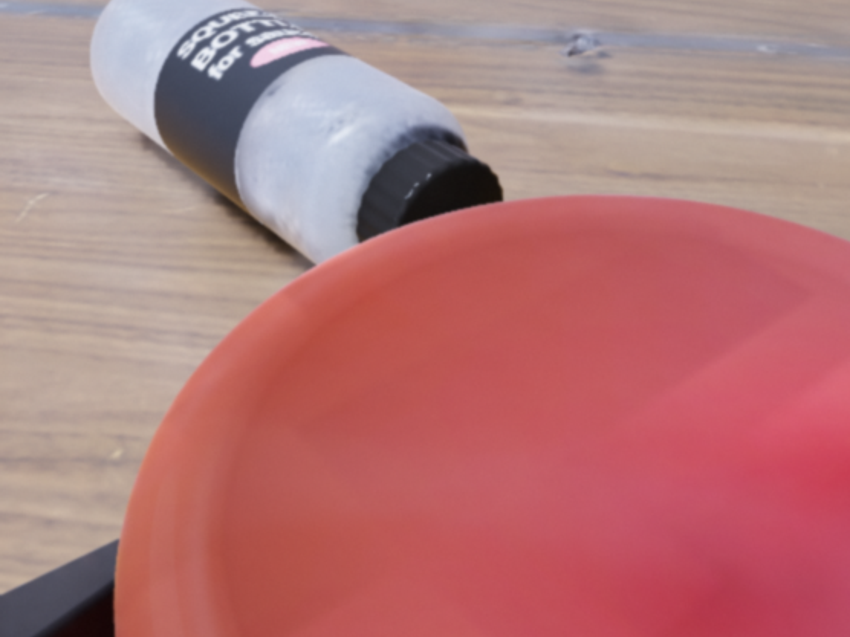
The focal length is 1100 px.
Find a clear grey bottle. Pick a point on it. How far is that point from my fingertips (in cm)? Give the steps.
Where the fingertips would meet: pixel (589, 573), depth ≈ 10.6 cm
Clear grey bottle: pixel (309, 159), depth ≈ 31.2 cm
Ahead = object depth − fingertip depth = 31.2 − 10.6 = 20.6 cm
Right of the fingertips ≈ -6.1 cm
Down from the fingertips ≈ -4.2 cm
Straight-line distance = √(ahead² + right² + down²) = √(20.6² + (-6.1)² + (-4.2)²) = 21.9 cm
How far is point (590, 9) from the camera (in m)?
0.536
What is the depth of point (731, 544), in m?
0.080
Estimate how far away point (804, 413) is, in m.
0.091
